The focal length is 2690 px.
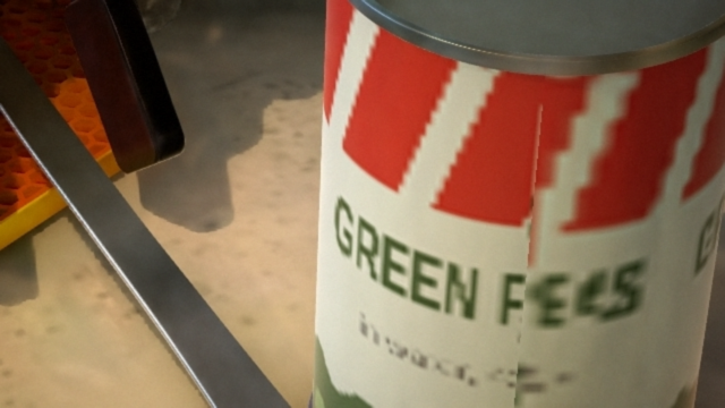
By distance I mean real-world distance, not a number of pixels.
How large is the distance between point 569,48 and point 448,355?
0.063m

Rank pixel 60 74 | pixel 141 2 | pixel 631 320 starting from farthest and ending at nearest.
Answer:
1. pixel 60 74
2. pixel 141 2
3. pixel 631 320

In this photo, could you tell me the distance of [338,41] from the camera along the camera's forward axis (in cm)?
45.8

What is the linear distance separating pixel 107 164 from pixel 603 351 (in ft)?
0.508

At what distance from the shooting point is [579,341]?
46.7 cm

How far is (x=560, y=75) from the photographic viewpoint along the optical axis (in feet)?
1.416

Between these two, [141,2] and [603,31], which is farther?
[141,2]

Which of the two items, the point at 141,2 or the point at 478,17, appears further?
the point at 141,2

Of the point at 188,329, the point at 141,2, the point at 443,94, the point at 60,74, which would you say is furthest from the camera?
the point at 60,74

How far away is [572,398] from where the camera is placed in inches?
18.70

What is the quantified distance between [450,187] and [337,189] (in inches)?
1.21

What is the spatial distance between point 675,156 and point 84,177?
142 millimetres

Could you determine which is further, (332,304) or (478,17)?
(332,304)

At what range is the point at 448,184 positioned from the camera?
0.450 metres

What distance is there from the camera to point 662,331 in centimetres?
47.6

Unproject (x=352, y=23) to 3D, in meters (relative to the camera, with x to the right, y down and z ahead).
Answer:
(-0.002, -0.030, 0.450)

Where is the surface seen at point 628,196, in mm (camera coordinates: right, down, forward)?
(44, -1, 451)

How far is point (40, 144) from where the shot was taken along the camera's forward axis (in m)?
0.548

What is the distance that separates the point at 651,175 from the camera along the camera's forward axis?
45.1 cm

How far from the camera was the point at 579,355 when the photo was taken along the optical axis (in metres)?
0.469

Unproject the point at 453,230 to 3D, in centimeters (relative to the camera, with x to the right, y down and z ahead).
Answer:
(1.5, 0.4, 45.5)

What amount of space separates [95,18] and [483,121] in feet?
0.467

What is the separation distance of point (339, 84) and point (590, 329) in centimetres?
6.1
